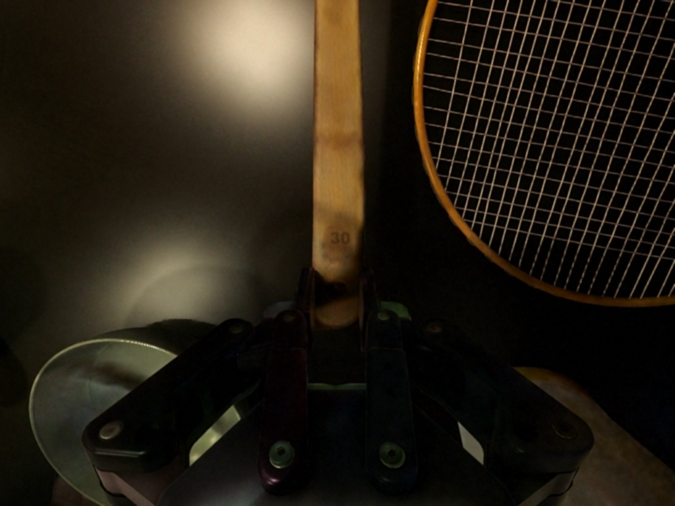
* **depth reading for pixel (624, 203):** 24.8 cm
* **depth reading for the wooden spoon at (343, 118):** 15.5 cm
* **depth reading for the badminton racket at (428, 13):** 21.5 cm
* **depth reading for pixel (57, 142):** 27.0 cm
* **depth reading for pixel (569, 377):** 28.9 cm
